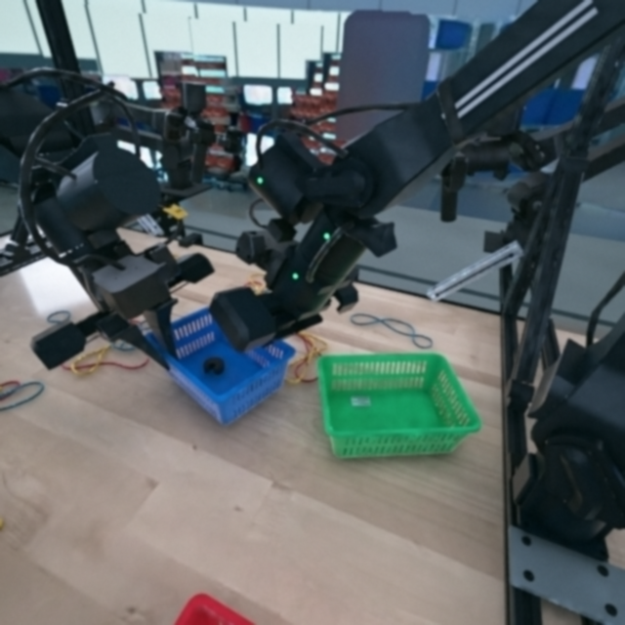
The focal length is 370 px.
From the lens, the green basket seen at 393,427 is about 16.6 inches away.
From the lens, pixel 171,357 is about 16.2 inches away.
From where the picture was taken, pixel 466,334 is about 22.8 inches away.
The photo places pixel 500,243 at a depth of 32.3 inches.
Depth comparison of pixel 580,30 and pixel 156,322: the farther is pixel 156,322.
